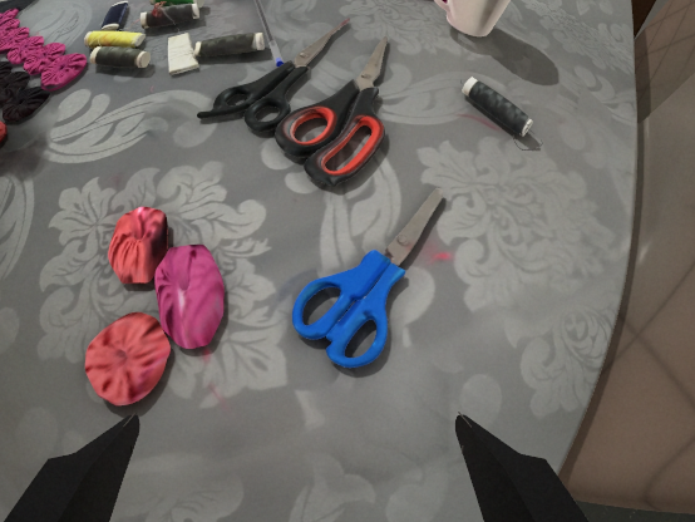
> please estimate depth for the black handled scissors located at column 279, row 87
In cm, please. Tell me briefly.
Looks like 29.3cm.
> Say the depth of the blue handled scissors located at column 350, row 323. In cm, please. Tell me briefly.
Depth: 20.5cm.
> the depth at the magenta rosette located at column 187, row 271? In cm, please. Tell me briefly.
21.7cm or so.
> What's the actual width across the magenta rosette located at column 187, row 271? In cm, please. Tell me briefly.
Approximately 3.7cm.
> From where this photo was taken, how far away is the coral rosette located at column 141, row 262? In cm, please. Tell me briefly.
22.0cm from the camera.
